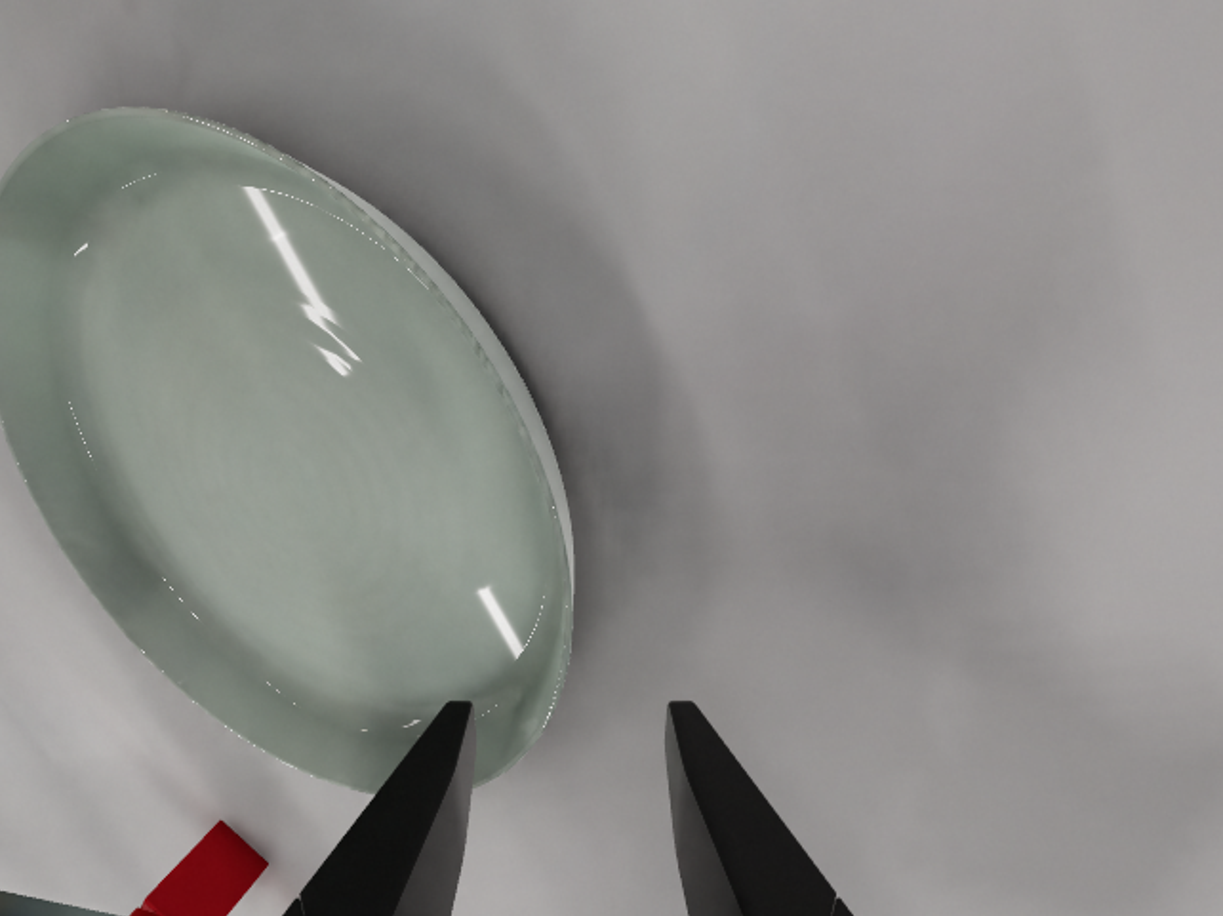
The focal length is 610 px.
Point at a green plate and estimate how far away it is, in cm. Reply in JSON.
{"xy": [193, 378], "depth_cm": 16.6}
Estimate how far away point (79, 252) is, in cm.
16.2
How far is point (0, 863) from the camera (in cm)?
49.3
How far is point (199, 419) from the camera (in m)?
0.172
